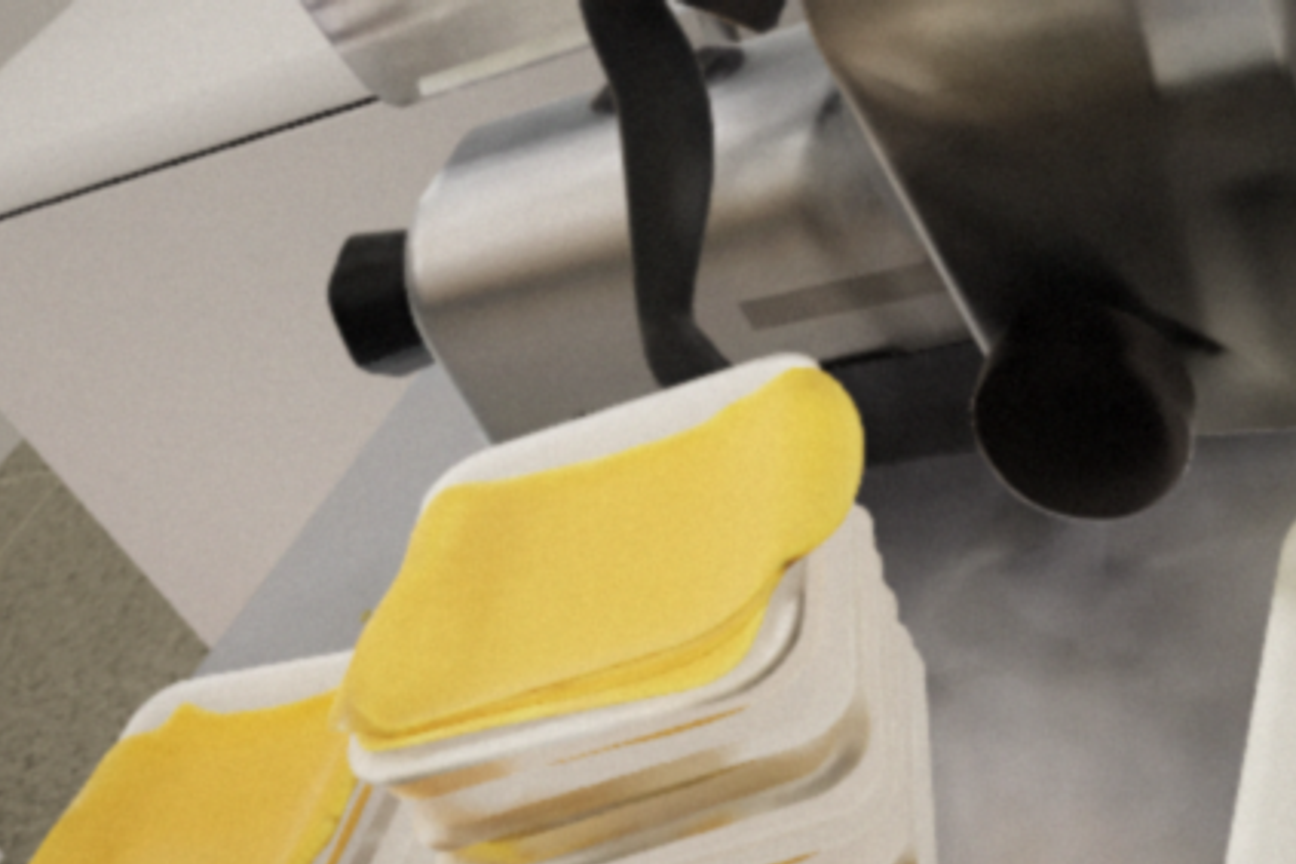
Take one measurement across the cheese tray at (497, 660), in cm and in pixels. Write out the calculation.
Physical span ≈ 14.7 cm
Opposite edges: (349, 660), (857, 490)
Span in the image = √((857 - 349)² + (660 - 490)²) = 536 px
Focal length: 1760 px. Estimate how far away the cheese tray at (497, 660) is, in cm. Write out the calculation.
Distance = focal length · physical span / span in the image = 1760 · 14.7 / 536 = 48.3 cm
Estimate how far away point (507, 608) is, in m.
0.48
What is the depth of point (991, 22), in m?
0.50
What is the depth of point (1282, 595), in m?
0.48
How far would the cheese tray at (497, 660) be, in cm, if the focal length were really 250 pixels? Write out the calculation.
Distance = focal length · physical span / span in the image = 250 · 14.7 / 536 = 6.9 cm
